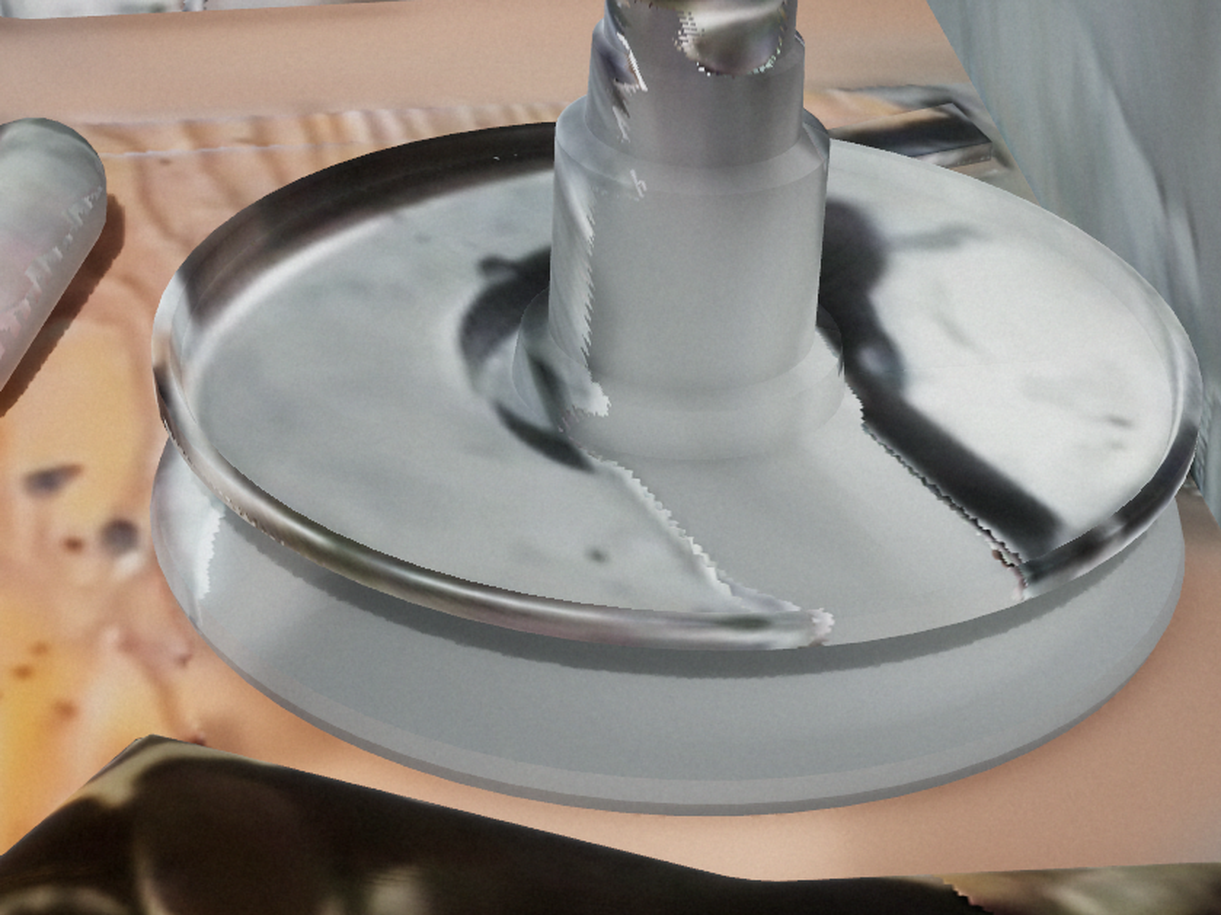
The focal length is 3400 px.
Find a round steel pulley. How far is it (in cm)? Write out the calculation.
Location: (951, 426)
Edge pixels: (157, 408), (1201, 408)
Apparent size = 1201 - 157 = 1044 px
Physical size: about 14.7 cm
Depth = focal length * physical size / apparent size = 3400 * 14.7 / 1044 = 47.9 cm
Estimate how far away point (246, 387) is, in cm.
47.3
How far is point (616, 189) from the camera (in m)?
0.456
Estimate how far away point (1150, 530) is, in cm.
49.4
